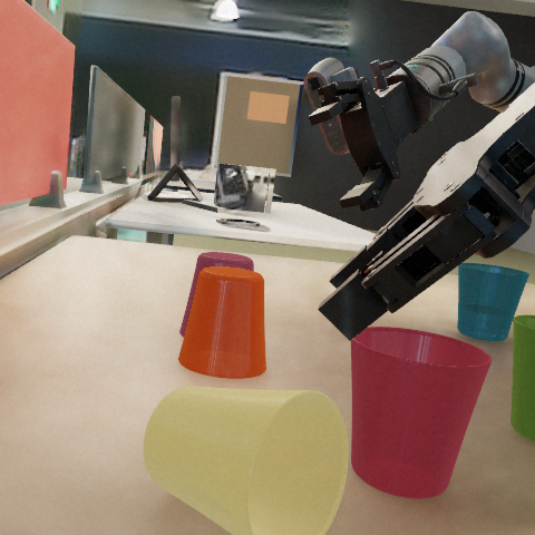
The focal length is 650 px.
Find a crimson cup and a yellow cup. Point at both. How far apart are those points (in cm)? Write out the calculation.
Crimson cup: pixel (440, 377), depth ~ 33.0 cm
Yellow cup: pixel (272, 461), depth ~ 34.0 cm
Difference in the image plane ~ 9.6 cm
Depth difference = 34.0 - 33.0 = 1.0 cm
Total distance = sqrt(difference in the image plane**2 + depth difference**2) = sqrt(9.6**2 + 1.0**2) = 9.7 cm
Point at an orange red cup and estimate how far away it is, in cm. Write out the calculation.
Location: (230, 307)
Edge pixels: (222, 266), (222, 377)
Size in the image = 377 - 266 = 111 px
Real size ~ 9.5 cm
Depth = focal length * real size / size in the image = 650 * 9.5 / 111 = 55.6 cm
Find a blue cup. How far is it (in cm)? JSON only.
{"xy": [483, 301], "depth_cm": 73.1}
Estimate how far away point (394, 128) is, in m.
0.543
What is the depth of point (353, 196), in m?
0.490
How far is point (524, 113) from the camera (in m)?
0.214
